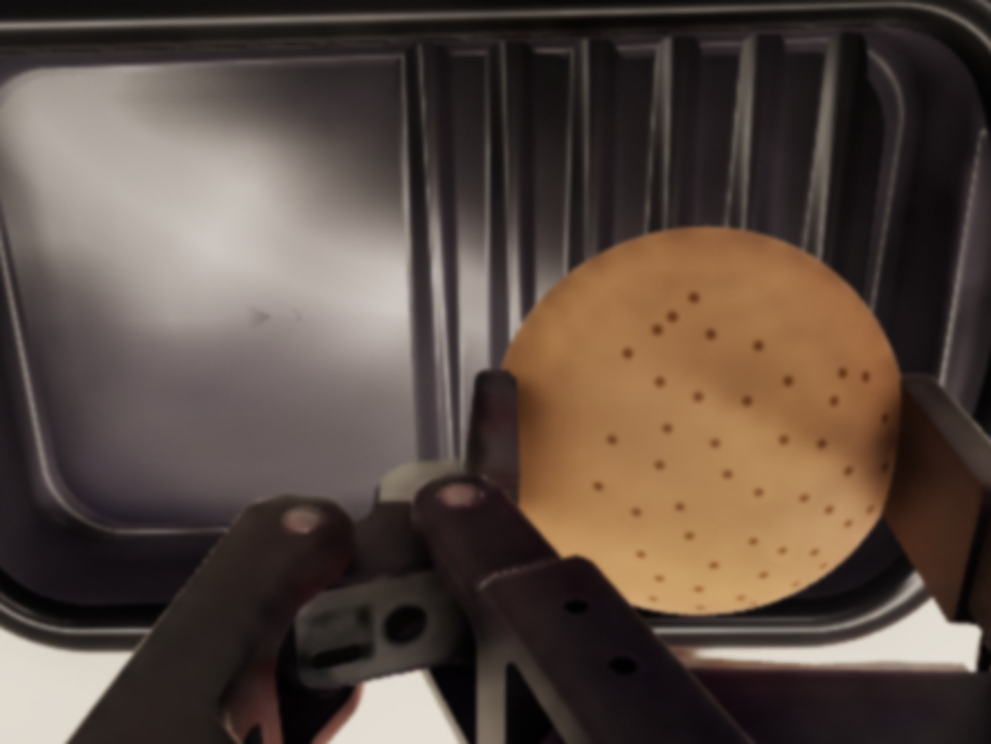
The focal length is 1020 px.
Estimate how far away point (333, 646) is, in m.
0.119
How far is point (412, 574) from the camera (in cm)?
11.8
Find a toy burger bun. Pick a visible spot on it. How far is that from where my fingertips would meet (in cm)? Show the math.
Where the fingertips would meet: pixel (689, 410), depth ~ 17.0 cm
Toy burger bun: pixel (677, 394), depth ~ 14.7 cm
Forward = object depth - fingertip depth = 14.7 - 17.0 = -2.3 cm
Right of the fingertips ~ -0.7 cm
Down from the fingertips ~ -0.3 cm
Distance = sqrt(forward**2 + right**2 + down**2) = sqrt((-2.3)**2 + (-0.7)**2 + (-0.3)**2) = 2.4 cm
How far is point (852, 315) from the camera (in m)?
0.149
